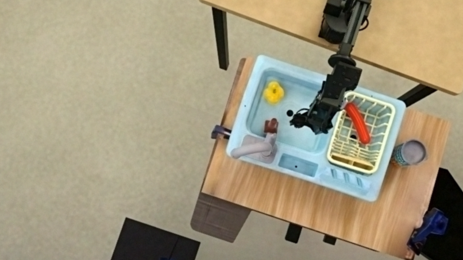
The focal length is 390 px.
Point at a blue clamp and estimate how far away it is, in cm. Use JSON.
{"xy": [437, 219], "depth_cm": 96.5}
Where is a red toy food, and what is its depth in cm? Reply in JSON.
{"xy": [365, 136], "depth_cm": 98.3}
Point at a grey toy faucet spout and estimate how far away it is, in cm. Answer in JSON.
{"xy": [261, 147], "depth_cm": 79.8}
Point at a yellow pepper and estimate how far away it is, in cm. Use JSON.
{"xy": [274, 88], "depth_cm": 96.6}
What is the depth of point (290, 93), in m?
1.03
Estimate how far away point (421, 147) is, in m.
0.98
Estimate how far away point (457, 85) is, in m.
1.09
